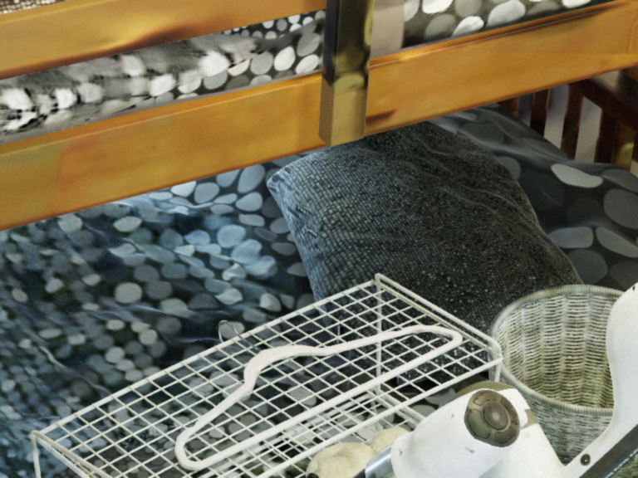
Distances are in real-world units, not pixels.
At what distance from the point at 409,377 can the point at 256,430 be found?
0.257m

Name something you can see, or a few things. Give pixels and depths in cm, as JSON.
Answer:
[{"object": "white clothes hanger", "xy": [252, 365], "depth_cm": 237.7}, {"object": "wicker basket", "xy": [581, 428], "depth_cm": 249.8}, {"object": "wire shelf", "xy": [462, 377], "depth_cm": 238.0}]

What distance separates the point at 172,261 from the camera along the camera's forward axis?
319.4cm

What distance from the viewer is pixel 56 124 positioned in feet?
6.821

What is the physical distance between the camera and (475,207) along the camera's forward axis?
310.8cm

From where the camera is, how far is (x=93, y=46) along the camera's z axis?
6.666ft

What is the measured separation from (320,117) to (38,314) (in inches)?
38.73

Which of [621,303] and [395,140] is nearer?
[621,303]

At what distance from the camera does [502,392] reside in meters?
2.156

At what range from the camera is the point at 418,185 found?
10.325ft

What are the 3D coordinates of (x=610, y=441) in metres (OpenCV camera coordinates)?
(0.318, 0.221, 2.077)

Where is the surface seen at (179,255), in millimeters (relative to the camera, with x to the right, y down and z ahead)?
(-237, 27, 3220)

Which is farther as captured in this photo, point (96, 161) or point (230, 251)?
point (230, 251)

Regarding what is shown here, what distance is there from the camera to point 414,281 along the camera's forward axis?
2.956m

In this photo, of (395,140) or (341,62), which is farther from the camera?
(395,140)

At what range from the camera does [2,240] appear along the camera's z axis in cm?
322.8

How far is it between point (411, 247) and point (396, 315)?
5.62 inches

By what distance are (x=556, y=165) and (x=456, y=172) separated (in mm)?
265
